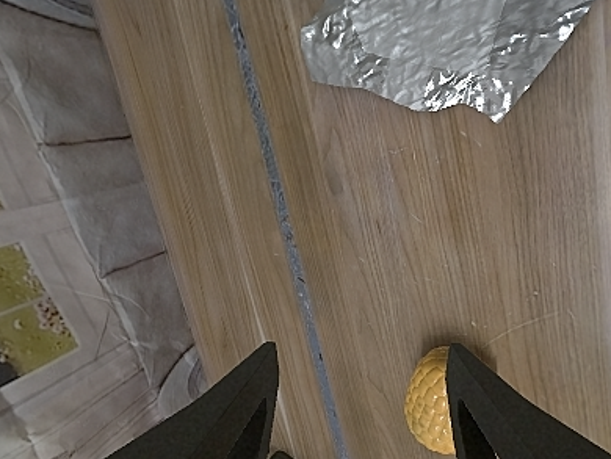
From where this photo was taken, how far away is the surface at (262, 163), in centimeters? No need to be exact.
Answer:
approx. 52 centimeters
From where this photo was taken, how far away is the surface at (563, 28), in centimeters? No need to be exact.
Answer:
approx. 28 centimeters
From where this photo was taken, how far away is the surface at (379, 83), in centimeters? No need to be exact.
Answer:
approx. 38 centimeters
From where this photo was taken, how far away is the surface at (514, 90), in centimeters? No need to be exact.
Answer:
approx. 32 centimeters
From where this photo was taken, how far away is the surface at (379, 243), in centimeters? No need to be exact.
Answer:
approx. 44 centimeters
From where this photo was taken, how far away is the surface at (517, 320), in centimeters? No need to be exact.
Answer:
approx. 36 centimeters
